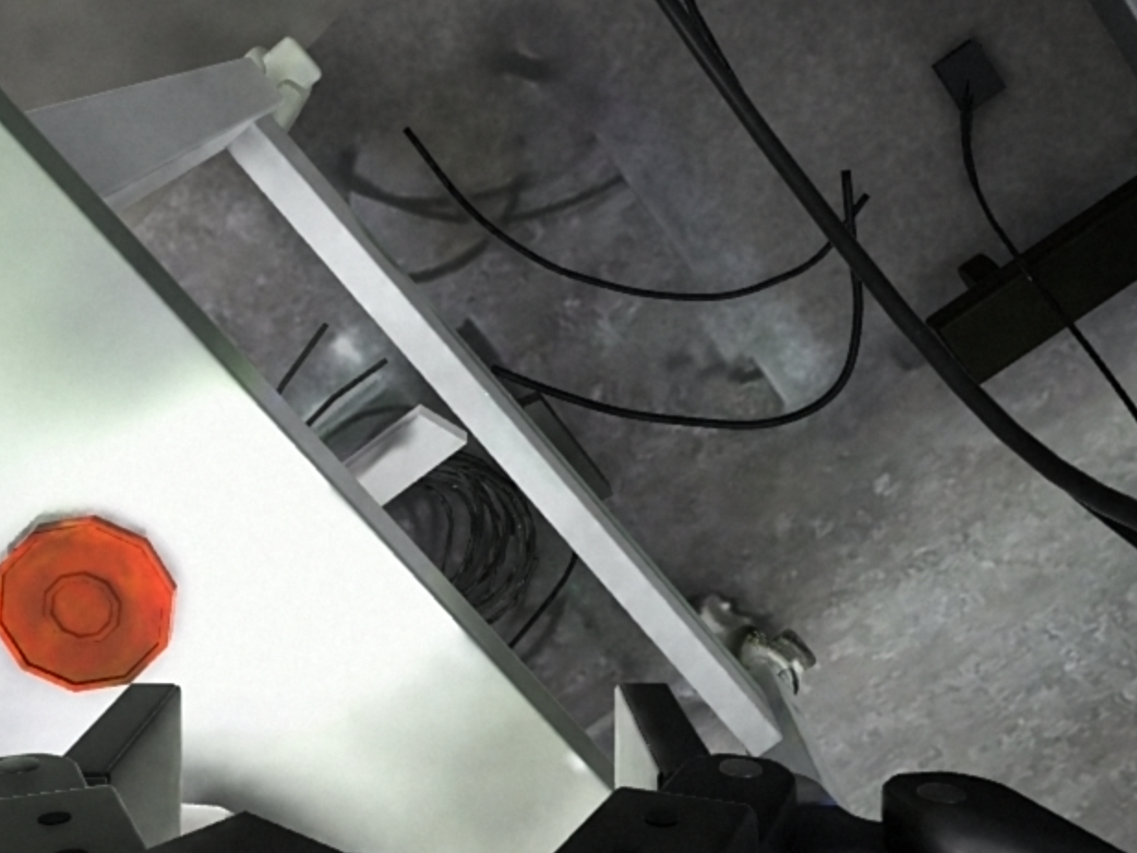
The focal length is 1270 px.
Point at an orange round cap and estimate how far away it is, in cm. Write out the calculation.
Location: (102, 575)
Opposite edges: (20, 668), (149, 539)
Size in pixels = sqrt((149 - 20)^2 + (668 - 539)^2) = 182 px
Actual size: about 6.6 cm
Distance = focal length * actual size / size in pixels = 1270 * 6.6 / 182 = 46.1 cm
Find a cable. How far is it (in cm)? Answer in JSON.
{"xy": [986, 405], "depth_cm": 60.9}
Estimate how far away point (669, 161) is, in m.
1.14
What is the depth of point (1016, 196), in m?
1.15
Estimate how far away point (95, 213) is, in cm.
41.9
